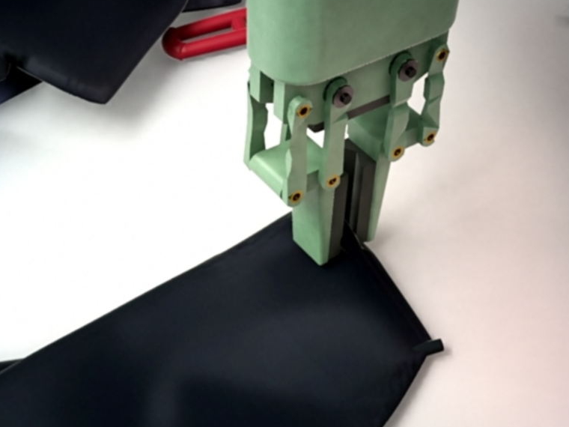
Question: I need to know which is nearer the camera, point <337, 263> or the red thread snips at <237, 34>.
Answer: Point <337, 263>.

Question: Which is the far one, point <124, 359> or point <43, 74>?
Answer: Point <43, 74>.

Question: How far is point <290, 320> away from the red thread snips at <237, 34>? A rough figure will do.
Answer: 21 cm.

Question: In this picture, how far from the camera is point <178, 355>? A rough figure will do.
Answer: 54 cm.

